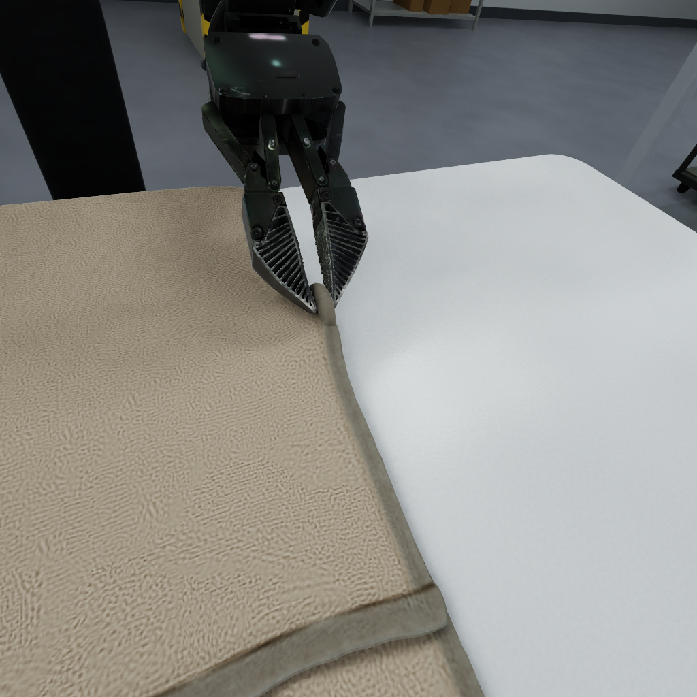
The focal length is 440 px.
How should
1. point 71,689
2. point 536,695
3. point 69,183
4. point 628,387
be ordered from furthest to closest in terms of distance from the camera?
point 69,183 > point 628,387 > point 536,695 > point 71,689

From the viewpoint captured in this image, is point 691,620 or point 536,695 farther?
point 691,620

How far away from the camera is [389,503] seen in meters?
0.220

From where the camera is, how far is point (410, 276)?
360 millimetres

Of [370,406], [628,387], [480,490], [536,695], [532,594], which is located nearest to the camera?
[536,695]

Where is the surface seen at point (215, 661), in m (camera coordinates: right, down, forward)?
(-0.052, 0.122, 0.170)

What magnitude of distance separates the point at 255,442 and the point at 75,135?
70.8cm

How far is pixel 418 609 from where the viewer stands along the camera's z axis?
0.188 m

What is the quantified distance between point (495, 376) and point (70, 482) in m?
0.252

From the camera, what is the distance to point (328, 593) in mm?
190

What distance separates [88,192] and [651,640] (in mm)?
902

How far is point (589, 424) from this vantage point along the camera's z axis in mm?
279

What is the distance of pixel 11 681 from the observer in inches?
6.22

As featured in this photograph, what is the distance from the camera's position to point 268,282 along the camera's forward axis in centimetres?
27.0

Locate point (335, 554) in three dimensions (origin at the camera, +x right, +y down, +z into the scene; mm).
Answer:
(-6, 95, 201)

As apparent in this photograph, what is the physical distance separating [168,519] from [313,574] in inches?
2.77

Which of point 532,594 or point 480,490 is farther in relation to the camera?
point 480,490

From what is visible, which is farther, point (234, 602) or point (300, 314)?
point (300, 314)

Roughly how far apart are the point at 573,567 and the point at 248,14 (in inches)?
14.44

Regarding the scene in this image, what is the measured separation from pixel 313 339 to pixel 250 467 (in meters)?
0.081

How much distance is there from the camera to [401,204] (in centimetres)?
43.6

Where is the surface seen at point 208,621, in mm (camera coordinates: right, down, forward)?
(-57, 111, 177)

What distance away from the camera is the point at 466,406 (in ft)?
0.909
